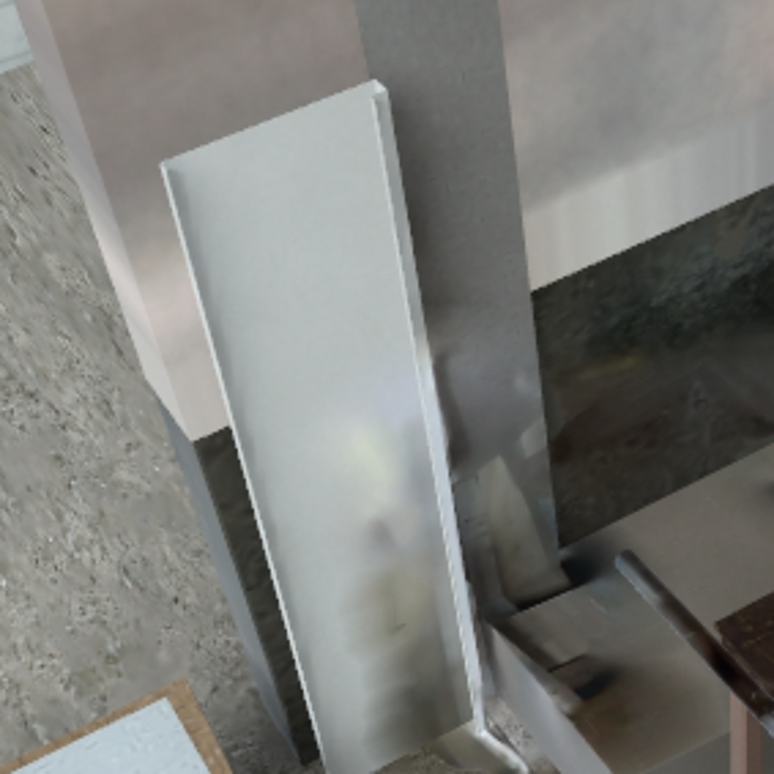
- Find the depth of the tall metal sheet seen at [332, 438]. (in feet) Return JSON.
- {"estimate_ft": 8.6}
- From this photo, how wide is the tall metal sheet seen at [332, 438] (feet)? Return JSON.
- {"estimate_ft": 1.1}
- Please compute the straight-line distance between the round metal bar seen at [698, 633] and the tall metal sheet seen at [332, 438]. (in feet) Return JSON.
- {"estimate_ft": 2.3}
